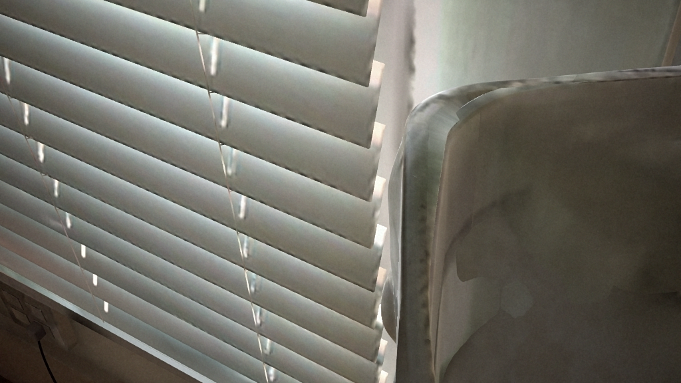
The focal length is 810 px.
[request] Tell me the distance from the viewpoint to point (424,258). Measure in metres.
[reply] 0.190 metres
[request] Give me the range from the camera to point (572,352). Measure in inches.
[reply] 12.6 inches
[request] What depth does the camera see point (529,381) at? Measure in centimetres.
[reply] 33.0 centimetres
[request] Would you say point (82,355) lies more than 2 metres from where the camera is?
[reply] No
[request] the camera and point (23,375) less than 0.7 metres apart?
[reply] No
